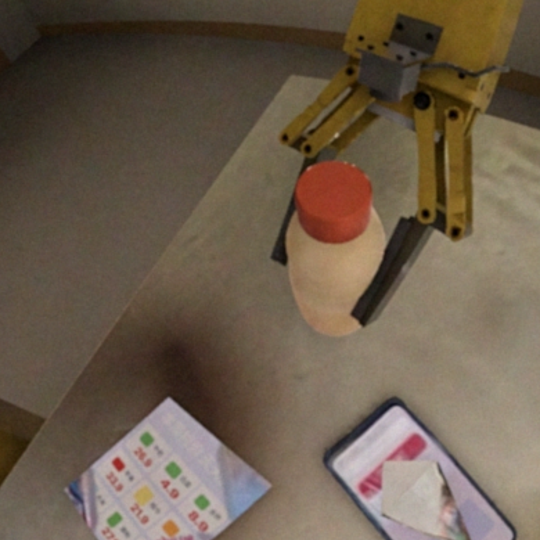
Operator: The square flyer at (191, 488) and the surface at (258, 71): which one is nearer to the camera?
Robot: square flyer at (191, 488)
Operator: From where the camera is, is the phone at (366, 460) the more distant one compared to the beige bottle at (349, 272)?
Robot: yes
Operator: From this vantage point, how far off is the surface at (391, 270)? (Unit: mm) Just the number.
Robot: 247
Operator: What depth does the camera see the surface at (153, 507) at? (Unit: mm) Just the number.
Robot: 322
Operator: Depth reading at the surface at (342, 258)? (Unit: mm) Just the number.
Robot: 231
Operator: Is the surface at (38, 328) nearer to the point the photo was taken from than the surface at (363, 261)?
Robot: no
